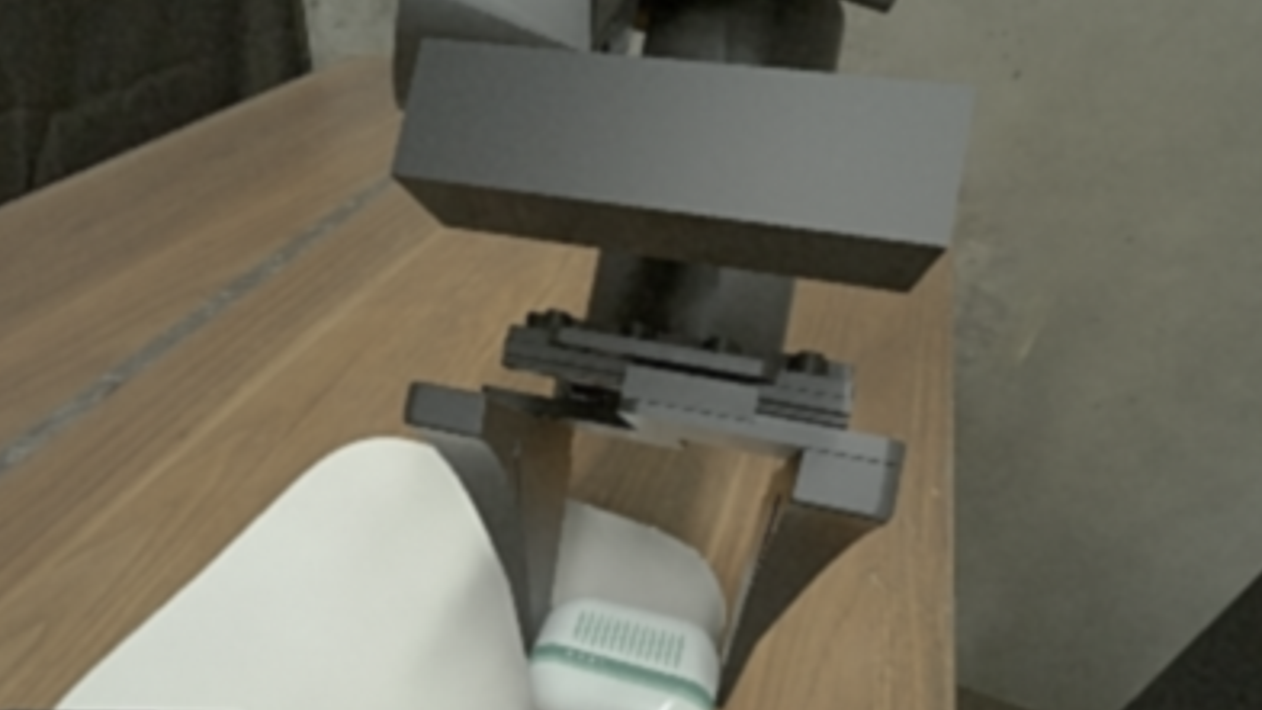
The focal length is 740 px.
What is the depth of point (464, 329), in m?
0.496
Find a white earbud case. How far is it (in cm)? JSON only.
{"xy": [647, 679], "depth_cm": 22.8}
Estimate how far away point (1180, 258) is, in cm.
77.5
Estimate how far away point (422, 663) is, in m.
0.301
